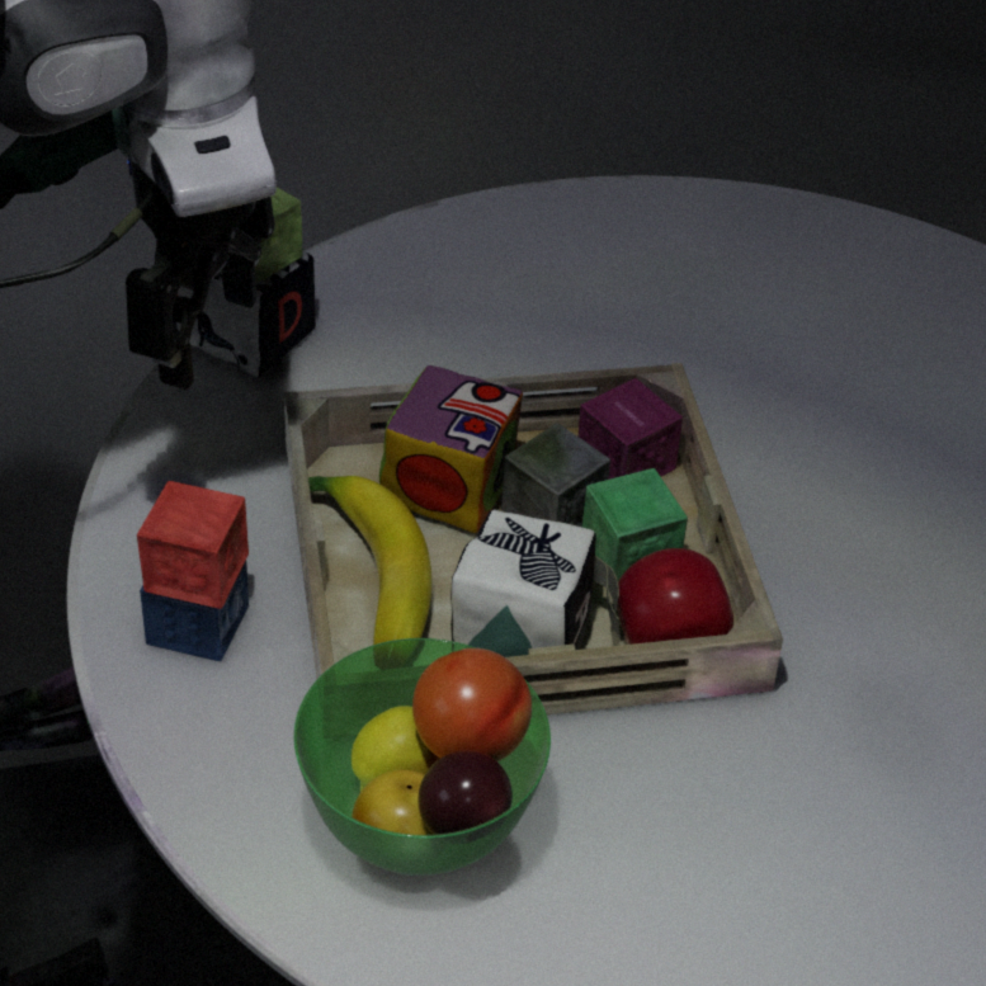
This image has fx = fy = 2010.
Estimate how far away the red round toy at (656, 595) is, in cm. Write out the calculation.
Real span ≈ 7.1 cm
Opposite edges: (618, 599), (725, 588)
Span in pixels = √((725 - 618)² + (599 - 588)²) = 108 px
Distance from the camera = focal length × real span / span in pixels = 2010 × 7.1 / 108 = 132.1 cm
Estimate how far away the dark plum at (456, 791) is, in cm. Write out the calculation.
Real span ≈ 5.4 cm
Opposite edges: (419, 804), (507, 774)
Span in pixels = √((507 - 419)² + (804 - 774)²) = 93 px
Distance from the camera = focal length × real span / span in pixels = 2010 × 5.4 / 93 = 116.7 cm
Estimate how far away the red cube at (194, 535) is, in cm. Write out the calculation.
Real span ≈ 7.4 cm
Opposite edges: (180, 599), (205, 488)
Span in pixels = √((205 - 180)² + (599 - 488)²) = 114 px
Distance from the camera = focal length × real span / span in pixels = 2010 × 7.4 / 114 = 130.5 cm
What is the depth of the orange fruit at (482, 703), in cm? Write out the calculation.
Real span ≈ 7.1 cm
Opposite edges: (412, 699), (531, 707)
Span in pixels = √((531 - 412)² + (707 - 699)²) = 119 px
Distance from the camera = focal length × real span / span in pixels = 2010 × 7.1 / 119 = 119.9 cm
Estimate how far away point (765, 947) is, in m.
1.19
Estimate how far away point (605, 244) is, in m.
1.71
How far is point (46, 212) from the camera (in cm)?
205.2
